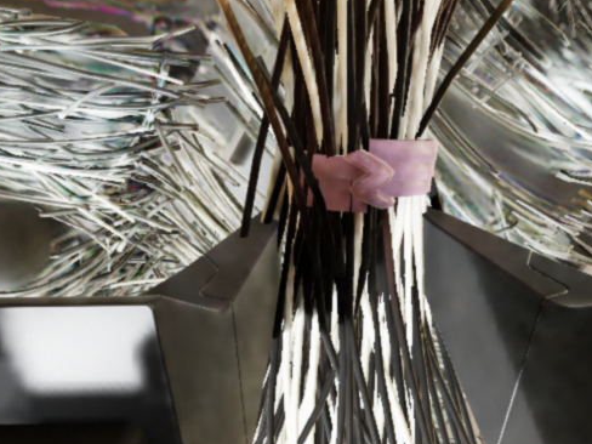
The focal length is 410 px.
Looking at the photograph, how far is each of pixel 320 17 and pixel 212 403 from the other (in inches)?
2.69

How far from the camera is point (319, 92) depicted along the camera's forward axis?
0.078 meters

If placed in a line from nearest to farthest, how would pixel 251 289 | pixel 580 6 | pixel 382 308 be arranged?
pixel 251 289 < pixel 382 308 < pixel 580 6

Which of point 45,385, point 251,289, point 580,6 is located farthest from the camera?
point 580,6

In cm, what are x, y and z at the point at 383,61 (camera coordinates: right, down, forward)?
(1.7, -3.2, 7.9)

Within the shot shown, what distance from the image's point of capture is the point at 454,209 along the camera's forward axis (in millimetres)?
164

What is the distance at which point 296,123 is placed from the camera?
0.277 ft

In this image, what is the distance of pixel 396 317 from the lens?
0.091 m

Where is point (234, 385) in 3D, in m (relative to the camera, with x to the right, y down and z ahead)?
(-0.009, 0.025, 0.063)

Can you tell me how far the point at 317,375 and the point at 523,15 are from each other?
0.139 metres

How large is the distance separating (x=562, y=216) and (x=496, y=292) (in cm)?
12.6

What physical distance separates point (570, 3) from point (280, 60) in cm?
12.1

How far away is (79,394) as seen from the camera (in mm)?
40

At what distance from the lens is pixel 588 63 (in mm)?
144

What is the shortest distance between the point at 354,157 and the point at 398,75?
0.062 feet

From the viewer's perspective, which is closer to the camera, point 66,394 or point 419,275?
point 66,394

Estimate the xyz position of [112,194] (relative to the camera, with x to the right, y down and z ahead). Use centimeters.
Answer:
(-6.6, -1.0, 14.7)

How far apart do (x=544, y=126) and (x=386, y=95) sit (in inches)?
4.03

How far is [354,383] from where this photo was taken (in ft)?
0.302

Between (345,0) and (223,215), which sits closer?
(345,0)

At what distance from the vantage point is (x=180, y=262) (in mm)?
183

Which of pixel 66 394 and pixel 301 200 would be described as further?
pixel 301 200

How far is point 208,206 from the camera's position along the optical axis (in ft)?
0.518
